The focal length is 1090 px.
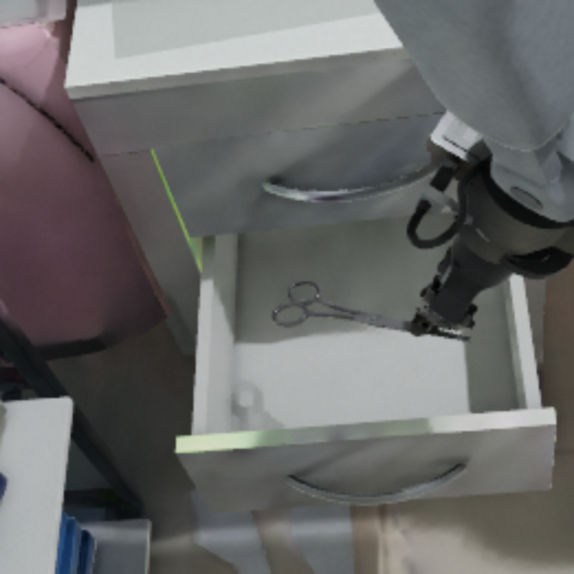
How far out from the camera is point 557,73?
0.507 metres

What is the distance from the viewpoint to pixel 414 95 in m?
0.873

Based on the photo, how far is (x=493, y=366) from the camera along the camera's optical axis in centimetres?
105.1

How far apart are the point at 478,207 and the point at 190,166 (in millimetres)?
345

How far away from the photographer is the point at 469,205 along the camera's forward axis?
68.3 cm

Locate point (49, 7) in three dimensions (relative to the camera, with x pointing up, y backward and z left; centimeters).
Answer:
(23.9, -92.2, 20.3)

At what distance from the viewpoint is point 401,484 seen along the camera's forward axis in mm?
985

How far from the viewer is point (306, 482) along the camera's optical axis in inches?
37.83

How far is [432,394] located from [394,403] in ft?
0.121

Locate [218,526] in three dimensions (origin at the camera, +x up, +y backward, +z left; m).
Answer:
(-0.319, -1.465, 0.091)

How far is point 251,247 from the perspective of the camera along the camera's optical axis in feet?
3.847

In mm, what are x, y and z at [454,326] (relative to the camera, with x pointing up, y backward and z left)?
(-28, -769, -118)

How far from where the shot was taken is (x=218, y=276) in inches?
41.93

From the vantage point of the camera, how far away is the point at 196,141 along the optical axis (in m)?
0.919
